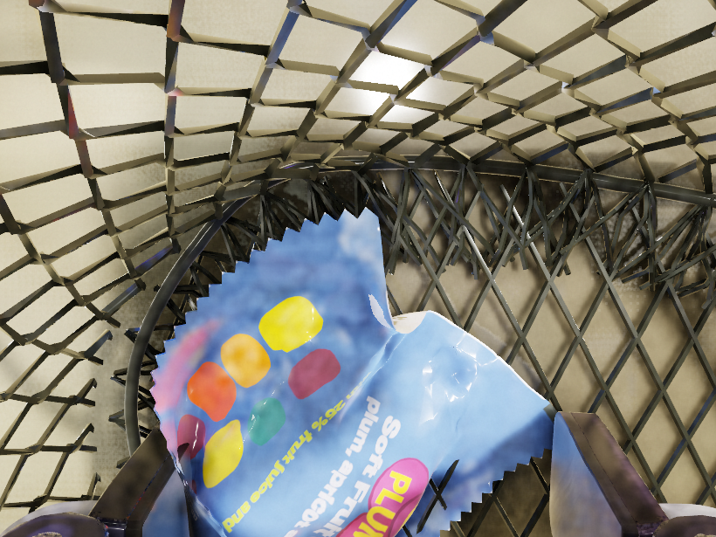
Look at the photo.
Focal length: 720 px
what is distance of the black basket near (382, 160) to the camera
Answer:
122 mm.
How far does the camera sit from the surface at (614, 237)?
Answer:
120 mm.
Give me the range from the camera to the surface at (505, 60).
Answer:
119 mm.
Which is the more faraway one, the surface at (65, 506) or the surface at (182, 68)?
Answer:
The surface at (182, 68).
